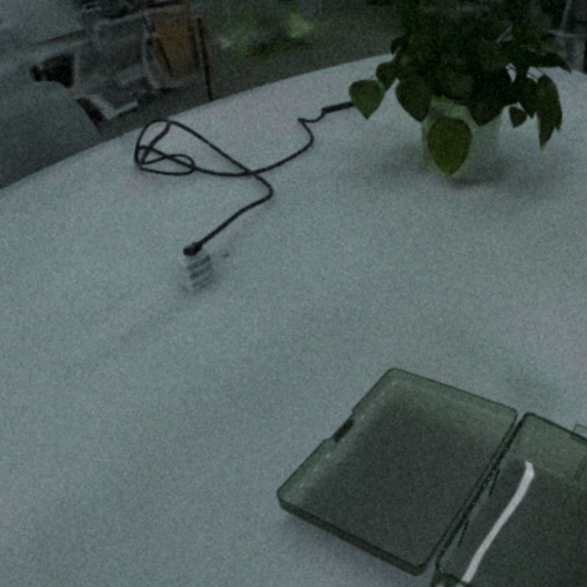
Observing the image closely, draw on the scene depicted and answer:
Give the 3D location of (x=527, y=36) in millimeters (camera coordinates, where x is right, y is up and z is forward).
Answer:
(333, 385, 744)

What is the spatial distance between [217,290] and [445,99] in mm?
507

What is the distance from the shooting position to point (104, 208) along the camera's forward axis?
88.8cm

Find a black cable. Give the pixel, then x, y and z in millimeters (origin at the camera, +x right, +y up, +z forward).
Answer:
(139,163), at (-253, 230, 952)

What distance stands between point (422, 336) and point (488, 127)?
454mm

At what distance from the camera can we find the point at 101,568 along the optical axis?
0.36 metres

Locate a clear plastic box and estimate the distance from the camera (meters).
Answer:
[538,520], 0.377 meters

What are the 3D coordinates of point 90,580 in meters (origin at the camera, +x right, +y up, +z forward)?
(-0.144, -0.198, 0.351)

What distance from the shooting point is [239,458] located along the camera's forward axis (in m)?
0.44

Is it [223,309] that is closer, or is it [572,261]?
[223,309]

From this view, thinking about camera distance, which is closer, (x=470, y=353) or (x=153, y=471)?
(x=153, y=471)

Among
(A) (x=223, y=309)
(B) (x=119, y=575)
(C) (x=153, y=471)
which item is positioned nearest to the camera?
(B) (x=119, y=575)

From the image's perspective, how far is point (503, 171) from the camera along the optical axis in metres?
0.94

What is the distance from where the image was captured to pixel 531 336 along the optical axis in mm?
562

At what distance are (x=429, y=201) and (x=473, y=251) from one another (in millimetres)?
150

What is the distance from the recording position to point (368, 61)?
5.780ft

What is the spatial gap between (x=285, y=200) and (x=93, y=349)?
1.271 ft

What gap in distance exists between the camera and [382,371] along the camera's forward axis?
52.4 centimetres

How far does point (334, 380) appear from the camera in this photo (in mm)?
516

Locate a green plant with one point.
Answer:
(456, 53)
